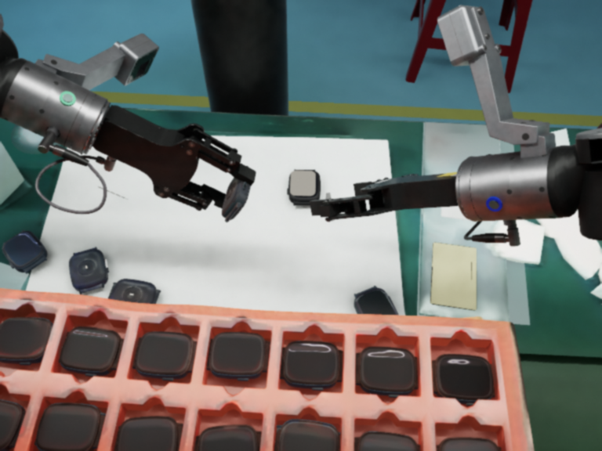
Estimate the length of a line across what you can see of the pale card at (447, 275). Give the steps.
Actual size: about 5.4 cm
Endpoints: (431, 275), (476, 277)
Size in the image = sqrt((476 - 431)^2 + (277 - 275)^2) = 45 px
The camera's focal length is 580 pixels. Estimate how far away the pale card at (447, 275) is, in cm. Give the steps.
Depth = focal length * actual size / size in the image = 580 * 5.4 / 45 = 69.6 cm
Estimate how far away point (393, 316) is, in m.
0.534
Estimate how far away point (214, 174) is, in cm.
78.7
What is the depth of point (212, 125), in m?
0.836
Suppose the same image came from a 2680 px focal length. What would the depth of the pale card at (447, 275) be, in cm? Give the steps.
Depth = focal length * actual size / size in the image = 2680 * 5.4 / 45 = 321.6 cm
